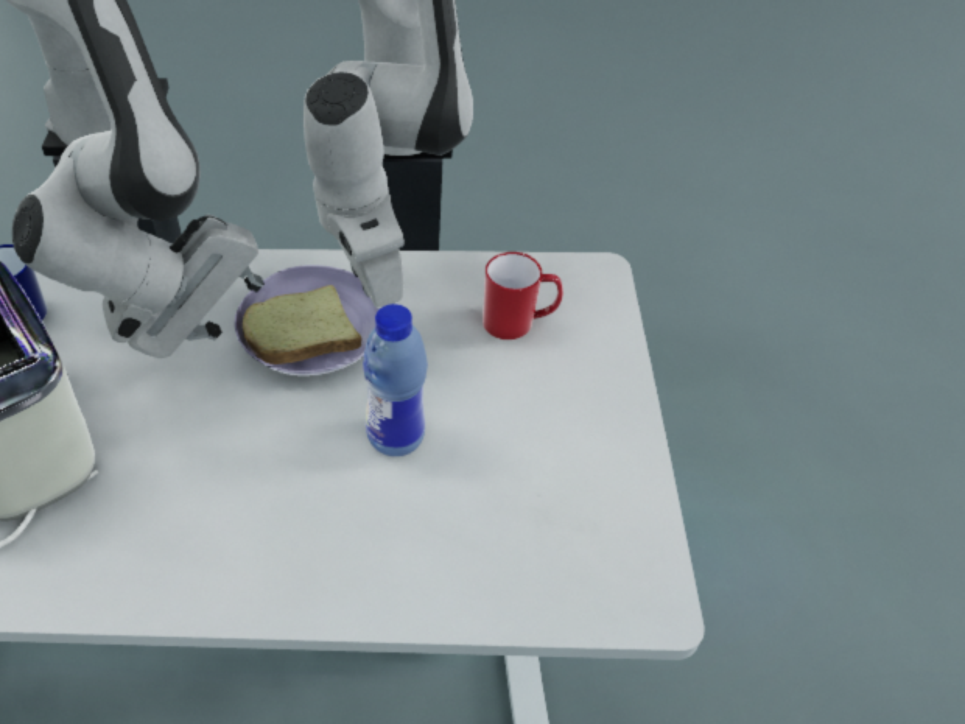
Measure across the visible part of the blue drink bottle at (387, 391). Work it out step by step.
Physical size ≈ 6.2 cm
Edge pixels: (368, 392), (423, 390)
Size in pixels = √((423 − 368)² + (392 − 390)²) = 55 px
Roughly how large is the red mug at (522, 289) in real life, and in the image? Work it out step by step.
Physical size ≈ 10.9 cm
Edge pixels: (522, 254), (522, 335)
Size in pixels = 335 − 254 = 81 px
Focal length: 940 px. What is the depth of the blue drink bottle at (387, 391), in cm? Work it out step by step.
Depth = focal length × physical size ÷ size in pixels = 940 × 6.2 ÷ 55 = 106.0 cm
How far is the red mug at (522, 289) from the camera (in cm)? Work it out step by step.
Depth = focal length × physical size ÷ size in pixels = 940 × 10.9 ÷ 81 = 126.5 cm
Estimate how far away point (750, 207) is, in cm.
244.1
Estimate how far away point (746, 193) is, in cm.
247.8
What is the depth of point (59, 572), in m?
1.041
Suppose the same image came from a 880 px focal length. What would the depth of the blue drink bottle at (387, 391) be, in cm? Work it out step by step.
Depth = focal length × physical size ÷ size in pixels = 880 × 6.2 ÷ 55 = 99.2 cm
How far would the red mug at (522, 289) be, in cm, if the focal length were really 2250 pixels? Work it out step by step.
Depth = focal length × physical size ÷ size in pixels = 2250 × 10.9 ÷ 81 = 302.8 cm
